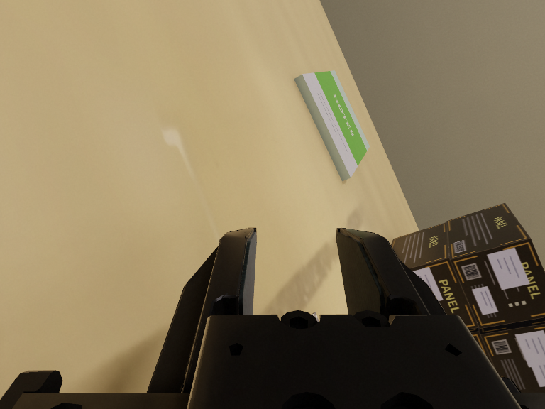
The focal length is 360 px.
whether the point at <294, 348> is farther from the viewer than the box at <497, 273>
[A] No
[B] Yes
A
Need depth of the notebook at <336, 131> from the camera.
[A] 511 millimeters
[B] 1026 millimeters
A
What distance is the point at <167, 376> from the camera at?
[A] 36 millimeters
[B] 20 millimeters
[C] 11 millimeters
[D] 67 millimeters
D
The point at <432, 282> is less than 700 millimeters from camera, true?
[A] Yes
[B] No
A
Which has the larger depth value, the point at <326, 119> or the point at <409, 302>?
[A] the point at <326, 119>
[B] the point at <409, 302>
A
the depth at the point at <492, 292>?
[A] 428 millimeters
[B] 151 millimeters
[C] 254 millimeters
A
